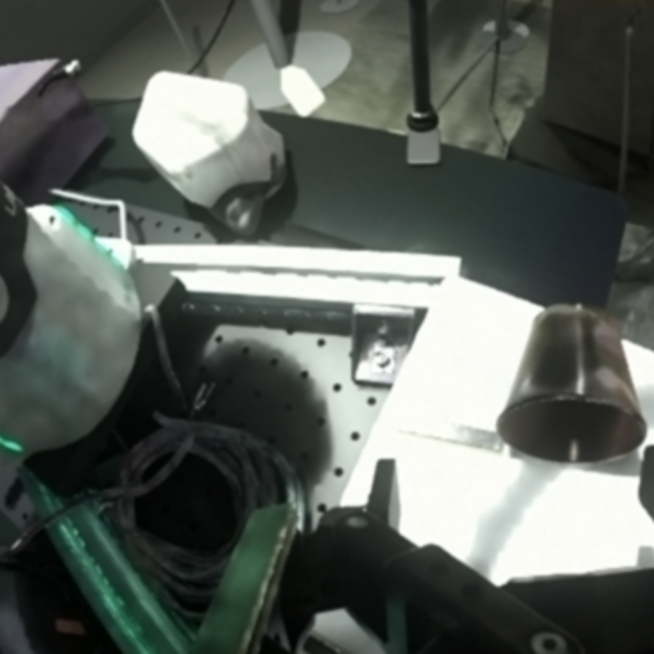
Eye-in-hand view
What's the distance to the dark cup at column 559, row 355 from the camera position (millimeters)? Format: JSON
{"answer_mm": 202}

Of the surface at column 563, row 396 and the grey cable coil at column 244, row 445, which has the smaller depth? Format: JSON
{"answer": "surface at column 563, row 396"}

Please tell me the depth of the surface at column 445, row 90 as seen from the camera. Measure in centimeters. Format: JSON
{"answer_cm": 152.4}

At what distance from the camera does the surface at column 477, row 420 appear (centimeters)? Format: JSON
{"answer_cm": 25.4}

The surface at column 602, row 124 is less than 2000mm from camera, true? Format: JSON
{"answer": true}

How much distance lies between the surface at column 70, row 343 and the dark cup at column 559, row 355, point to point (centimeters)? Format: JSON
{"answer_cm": 26.4}

